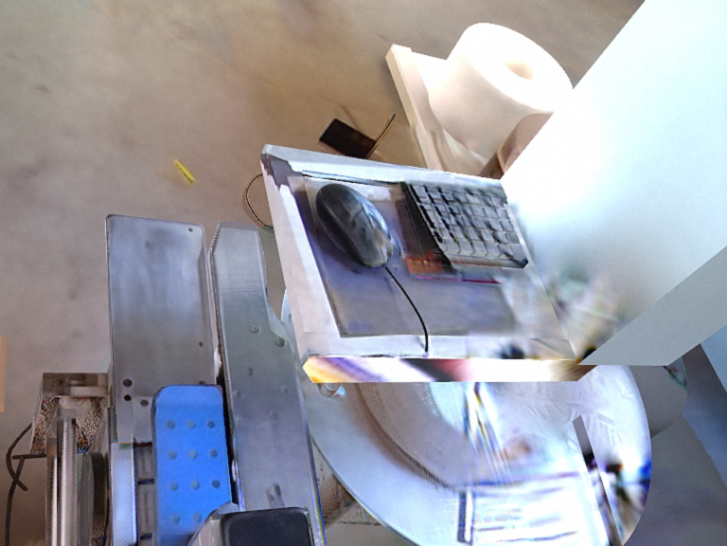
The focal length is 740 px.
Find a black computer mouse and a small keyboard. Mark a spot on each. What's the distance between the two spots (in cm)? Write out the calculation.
Black computer mouse: pixel (373, 250), depth ≈ 74.7 cm
Small keyboard: pixel (444, 218), depth ≈ 82.9 cm
Gap in the image plane ≈ 9.0 cm
Depth gap = 82.9 - 74.7 = 8.2 cm
Straight-line distance = √(gap in the image plane² + depth gap²) = √(9.0² + 8.2²) = 12.2 cm
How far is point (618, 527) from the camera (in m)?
1.143
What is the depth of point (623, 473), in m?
1.215
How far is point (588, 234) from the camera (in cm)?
79.7
